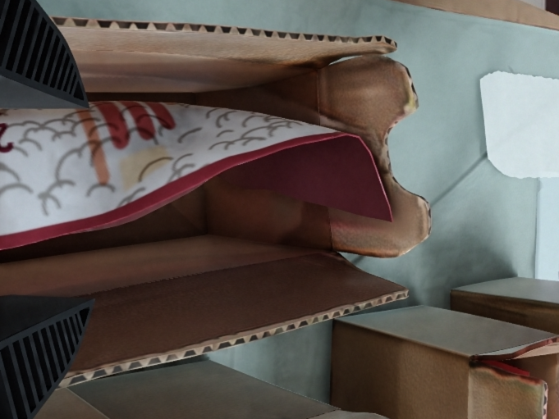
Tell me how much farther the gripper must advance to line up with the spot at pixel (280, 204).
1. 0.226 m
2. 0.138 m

1

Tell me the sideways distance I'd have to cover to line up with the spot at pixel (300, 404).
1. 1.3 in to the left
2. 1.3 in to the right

2

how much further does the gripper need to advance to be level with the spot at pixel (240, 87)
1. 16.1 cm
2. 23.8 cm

2

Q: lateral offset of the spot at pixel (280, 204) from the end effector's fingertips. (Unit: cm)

1.6 cm to the right

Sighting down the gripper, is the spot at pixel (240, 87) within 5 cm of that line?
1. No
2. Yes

1

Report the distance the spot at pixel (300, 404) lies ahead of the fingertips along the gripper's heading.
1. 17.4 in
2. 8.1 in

2

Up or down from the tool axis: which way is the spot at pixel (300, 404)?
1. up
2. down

2

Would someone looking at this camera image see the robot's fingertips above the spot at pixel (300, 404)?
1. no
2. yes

2

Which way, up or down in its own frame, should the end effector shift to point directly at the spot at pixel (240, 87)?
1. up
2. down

1

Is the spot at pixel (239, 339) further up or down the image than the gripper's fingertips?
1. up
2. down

2

